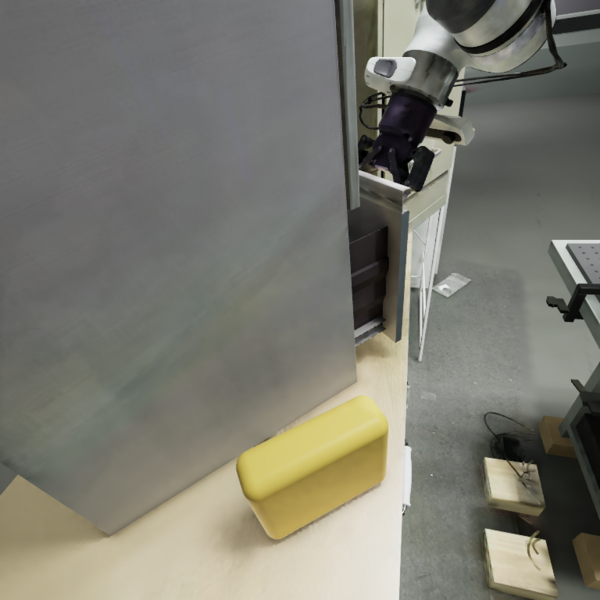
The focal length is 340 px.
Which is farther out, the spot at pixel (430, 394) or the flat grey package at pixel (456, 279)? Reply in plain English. The flat grey package at pixel (456, 279) is the farther one.
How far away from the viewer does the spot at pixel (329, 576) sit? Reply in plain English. Roughly 43.0cm from the viewpoint.
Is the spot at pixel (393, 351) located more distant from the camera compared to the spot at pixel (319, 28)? yes
